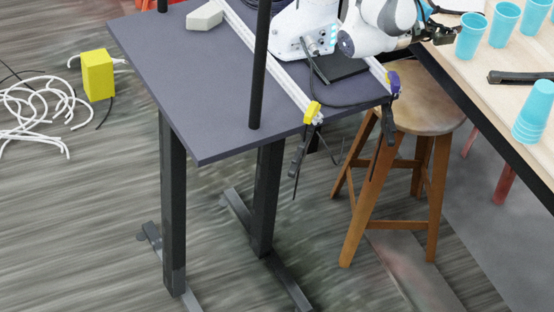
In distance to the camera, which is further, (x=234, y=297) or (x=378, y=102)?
(x=234, y=297)

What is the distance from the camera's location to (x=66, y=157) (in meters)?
3.294

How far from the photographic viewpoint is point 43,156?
3287mm

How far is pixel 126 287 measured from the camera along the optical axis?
2.923 m

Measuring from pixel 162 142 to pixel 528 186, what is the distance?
992mm

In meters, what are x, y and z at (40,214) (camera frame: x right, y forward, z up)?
(-0.863, 3.100, -0.212)

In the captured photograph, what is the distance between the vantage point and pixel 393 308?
9.721 feet

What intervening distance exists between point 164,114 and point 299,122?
0.346 metres

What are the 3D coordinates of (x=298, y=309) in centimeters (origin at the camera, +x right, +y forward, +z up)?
(7.4, 289.6, -52.1)

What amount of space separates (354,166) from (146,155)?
0.826 meters

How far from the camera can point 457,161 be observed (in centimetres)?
346.7

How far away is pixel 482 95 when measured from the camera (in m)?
2.221

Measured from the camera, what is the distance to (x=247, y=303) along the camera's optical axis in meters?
2.924

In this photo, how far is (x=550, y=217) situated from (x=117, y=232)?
1659mm

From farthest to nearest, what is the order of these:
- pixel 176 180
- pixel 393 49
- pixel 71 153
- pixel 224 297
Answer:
pixel 71 153
pixel 224 297
pixel 176 180
pixel 393 49

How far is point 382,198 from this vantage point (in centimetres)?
329.7

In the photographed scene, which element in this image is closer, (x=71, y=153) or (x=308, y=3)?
(x=308, y=3)
